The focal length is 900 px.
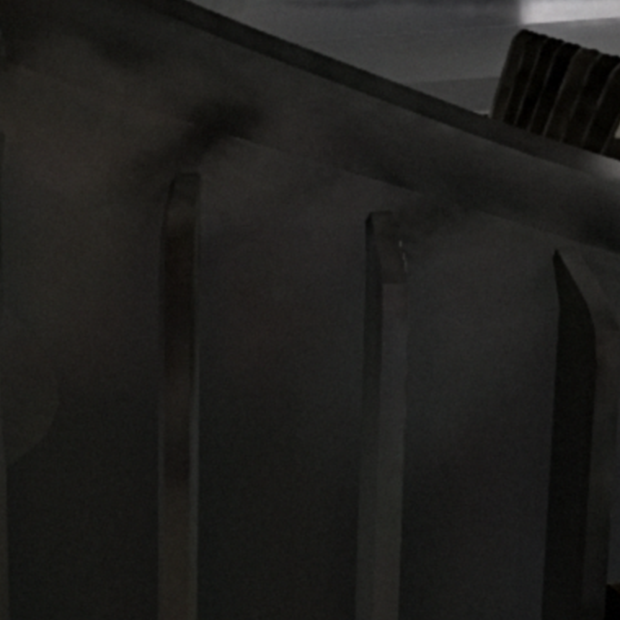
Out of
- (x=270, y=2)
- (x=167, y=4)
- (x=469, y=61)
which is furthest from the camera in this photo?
(x=270, y=2)

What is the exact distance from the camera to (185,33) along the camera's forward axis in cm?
11.3

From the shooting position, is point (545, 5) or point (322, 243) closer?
point (322, 243)

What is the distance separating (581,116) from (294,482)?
95 mm

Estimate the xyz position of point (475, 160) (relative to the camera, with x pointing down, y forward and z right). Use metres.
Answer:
(-0.018, 0.109, 0.020)

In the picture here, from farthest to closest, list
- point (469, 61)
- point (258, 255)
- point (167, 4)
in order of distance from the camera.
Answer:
point (469, 61), point (167, 4), point (258, 255)

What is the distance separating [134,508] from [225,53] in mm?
57

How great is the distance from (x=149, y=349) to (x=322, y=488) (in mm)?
24

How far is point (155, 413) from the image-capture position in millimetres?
96

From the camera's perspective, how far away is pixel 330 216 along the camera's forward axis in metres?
0.10

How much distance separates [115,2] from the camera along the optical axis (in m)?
0.11

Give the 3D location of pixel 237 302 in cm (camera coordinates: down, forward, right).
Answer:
(-0.1, 9.5, -0.8)

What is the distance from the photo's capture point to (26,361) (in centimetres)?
9.4

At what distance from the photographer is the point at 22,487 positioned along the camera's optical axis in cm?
9.6

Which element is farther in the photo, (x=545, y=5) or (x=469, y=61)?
(x=545, y=5)

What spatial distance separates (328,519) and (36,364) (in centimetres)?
3.6

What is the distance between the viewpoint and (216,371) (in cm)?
9.6

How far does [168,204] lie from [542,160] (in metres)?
0.06

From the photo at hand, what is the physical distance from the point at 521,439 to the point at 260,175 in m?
0.04

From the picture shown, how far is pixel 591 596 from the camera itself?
0.09m

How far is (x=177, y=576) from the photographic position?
3.47 inches

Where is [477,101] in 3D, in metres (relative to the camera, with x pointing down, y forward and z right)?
(-0.058, 0.253, 0.047)

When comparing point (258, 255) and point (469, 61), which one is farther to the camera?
point (469, 61)
